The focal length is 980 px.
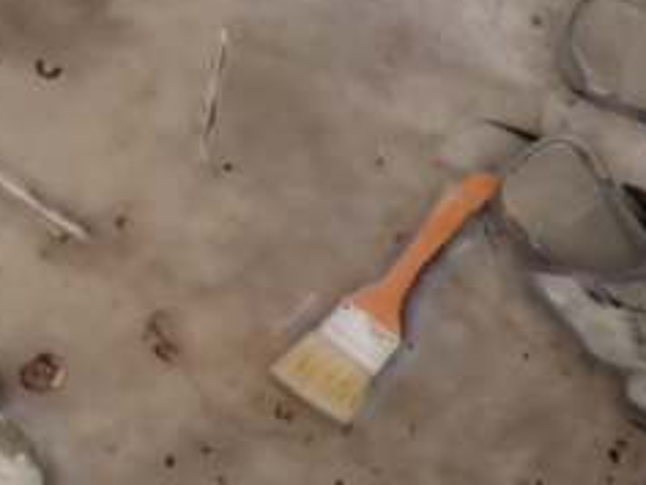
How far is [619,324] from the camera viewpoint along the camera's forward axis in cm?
58.6

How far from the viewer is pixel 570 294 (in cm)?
59.0

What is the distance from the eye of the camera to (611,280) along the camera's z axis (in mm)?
574

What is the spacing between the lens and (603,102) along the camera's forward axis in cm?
64.2

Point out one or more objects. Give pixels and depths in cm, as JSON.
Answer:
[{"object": "paint brush", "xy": [310, 374], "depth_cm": 57.8}]

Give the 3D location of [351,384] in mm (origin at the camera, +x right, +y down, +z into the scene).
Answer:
(17, 82, 582)

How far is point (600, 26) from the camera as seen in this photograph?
2.088 feet

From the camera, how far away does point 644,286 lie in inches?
22.18

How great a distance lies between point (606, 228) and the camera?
0.618 metres

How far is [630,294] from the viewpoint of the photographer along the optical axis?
1.867ft
